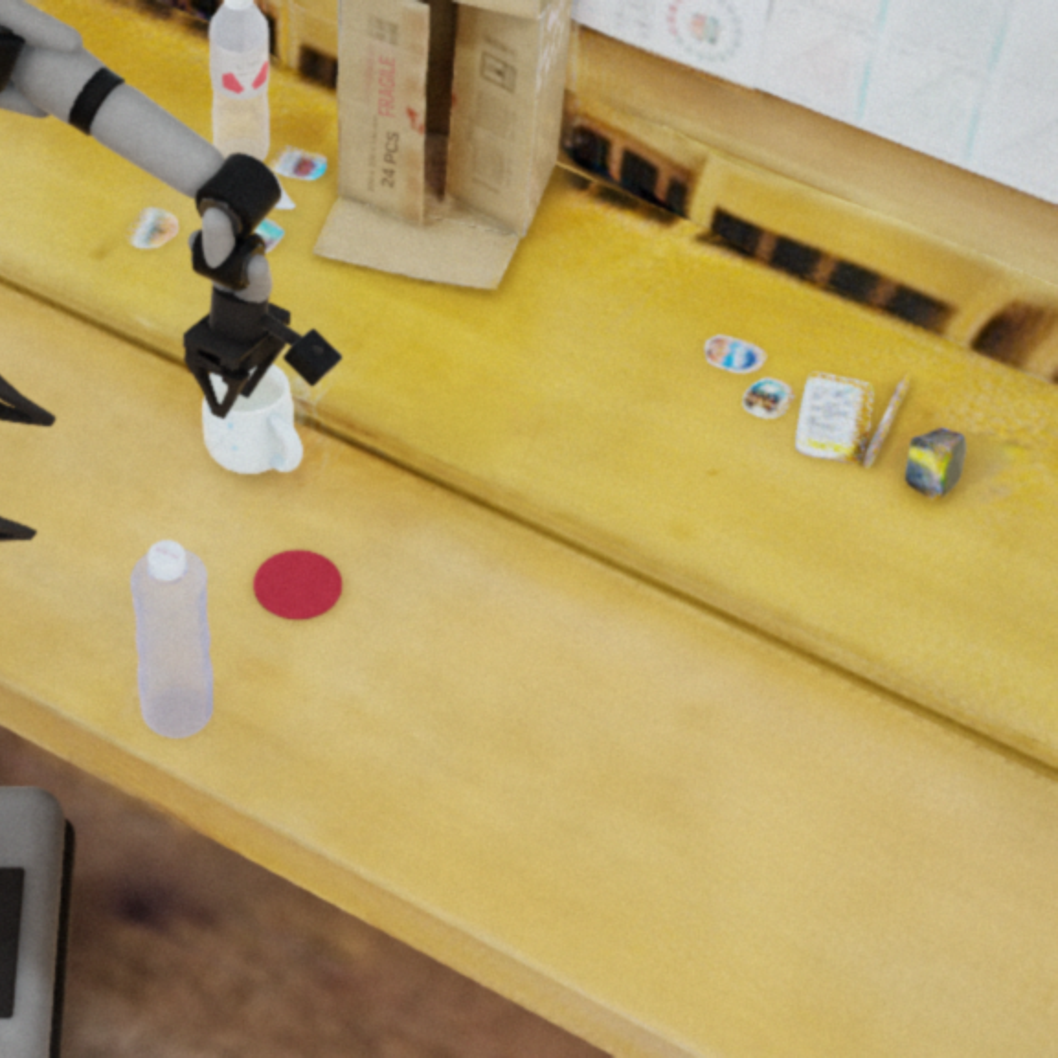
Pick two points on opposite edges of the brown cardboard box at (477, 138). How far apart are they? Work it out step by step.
True size ≈ 25.7 cm
Opposite edges: (338, 125), (558, 147)
Size in pixels = sqrt((558 - 338)^2 + (147 - 125)^2) = 221 px
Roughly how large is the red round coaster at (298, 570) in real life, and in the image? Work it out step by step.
True size ≈ 8.8 cm
Opposite edges: (253, 585), (341, 585)
Size in pixels = 341 - 253 = 88 px
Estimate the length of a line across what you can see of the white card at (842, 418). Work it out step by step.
True size ≈ 7.3 cm
Opposite edges: (801, 411), (870, 424)
Size in pixels = sqrt((870 - 801)^2 + (424 - 411)^2) = 70 px
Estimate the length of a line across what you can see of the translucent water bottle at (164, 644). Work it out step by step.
True size ≈ 6.9 cm
Opposite edges: (136, 646), (211, 642)
Size in pixels = sqrt((211 - 136)^2 + (646 - 642)^2) = 75 px
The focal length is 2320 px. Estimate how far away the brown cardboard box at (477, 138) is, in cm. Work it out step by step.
Depth = focal length * true size / size in pixels = 2320 * 25.7 / 221 = 269.8 cm
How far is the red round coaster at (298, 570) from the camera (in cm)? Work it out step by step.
Depth = focal length * true size / size in pixels = 2320 * 8.8 / 88 = 232.0 cm
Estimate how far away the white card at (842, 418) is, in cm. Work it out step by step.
Depth = focal length * true size / size in pixels = 2320 * 7.3 / 70 = 241.9 cm
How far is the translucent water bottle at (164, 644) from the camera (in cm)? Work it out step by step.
Depth = focal length * true size / size in pixels = 2320 * 6.9 / 75 = 213.4 cm
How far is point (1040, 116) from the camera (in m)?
2.32
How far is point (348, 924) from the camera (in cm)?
295.6
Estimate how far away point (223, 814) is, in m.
2.18
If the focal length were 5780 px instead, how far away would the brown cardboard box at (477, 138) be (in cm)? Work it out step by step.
Depth = focal length * true size / size in pixels = 5780 * 25.7 / 221 = 672.2 cm
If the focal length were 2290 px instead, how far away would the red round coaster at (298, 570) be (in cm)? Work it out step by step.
Depth = focal length * true size / size in pixels = 2290 * 8.8 / 88 = 229.0 cm
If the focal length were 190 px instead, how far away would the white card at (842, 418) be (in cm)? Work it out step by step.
Depth = focal length * true size / size in pixels = 190 * 7.3 / 70 = 19.8 cm
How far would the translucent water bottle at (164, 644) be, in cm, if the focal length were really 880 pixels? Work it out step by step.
Depth = focal length * true size / size in pixels = 880 * 6.9 / 75 = 81.0 cm
